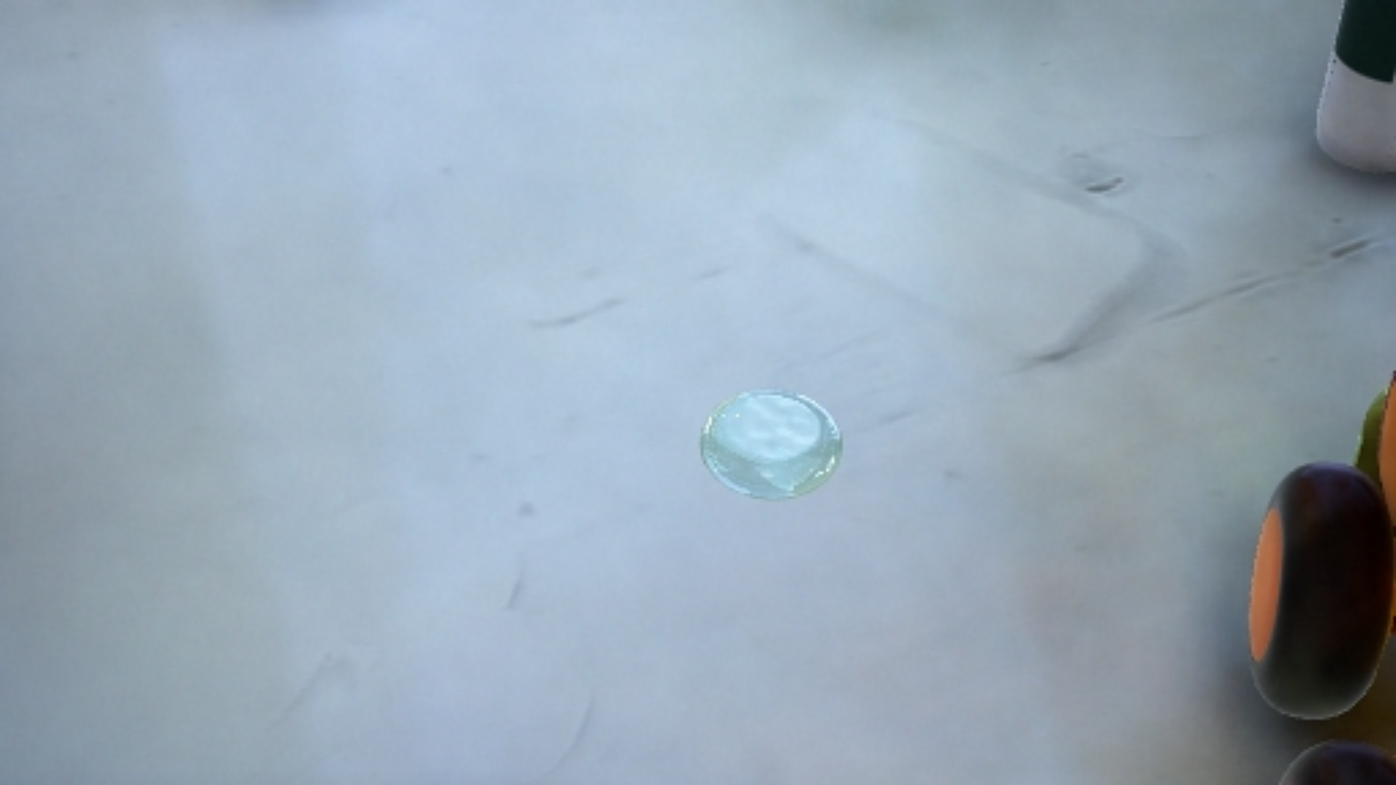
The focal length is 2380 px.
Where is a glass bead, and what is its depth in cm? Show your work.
Position in the image: (748, 432)
Edge pixels: (701, 445), (842, 445)
Size in pixels = 842 - 701 = 141 px
Real size ≈ 1.8 cm
Depth = focal length × real size / size in pixels = 2380 × 1.8 / 141 = 30.4 cm
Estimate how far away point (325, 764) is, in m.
0.275
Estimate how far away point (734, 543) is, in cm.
30.3
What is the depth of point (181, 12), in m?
0.393
